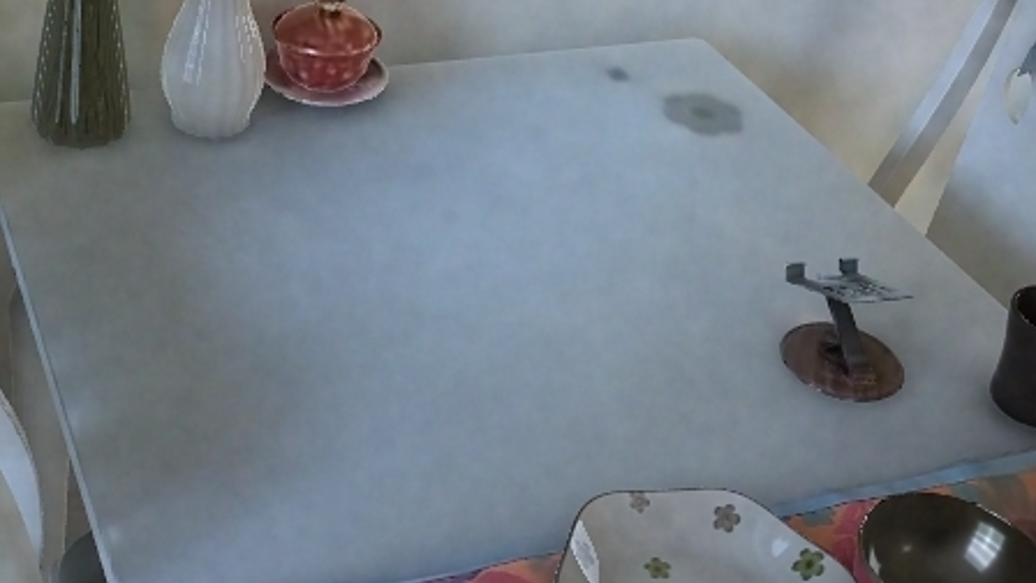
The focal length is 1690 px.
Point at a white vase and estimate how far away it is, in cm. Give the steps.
Location: (232, 56)
Endpoints: (164, 49), (263, 49)
Apparent size = 263 - 164 = 99 px
True size: about 9.0 cm
Depth = focal length * true size / apparent size = 1690 * 9.0 / 99 = 153.6 cm
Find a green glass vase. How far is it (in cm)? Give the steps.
Location: (91, 102)
Endpoints: (41, 27), (122, 27)
Apparent size = 122 - 41 = 81 px
True size: about 7.1 cm
Depth = focal length * true size / apparent size = 1690 * 7.1 / 81 = 148.1 cm
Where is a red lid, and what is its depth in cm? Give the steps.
Location: (334, 19)
Endpoints: (277, 23), (372, 23)
Apparent size = 372 - 277 = 95 px
True size: about 9.2 cm
Depth = focal length * true size / apparent size = 1690 * 9.2 / 95 = 163.7 cm
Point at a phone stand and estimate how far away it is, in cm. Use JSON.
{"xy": [854, 357], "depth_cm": 134.7}
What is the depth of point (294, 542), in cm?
112.9
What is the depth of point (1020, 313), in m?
1.34
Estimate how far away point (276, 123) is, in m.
1.61
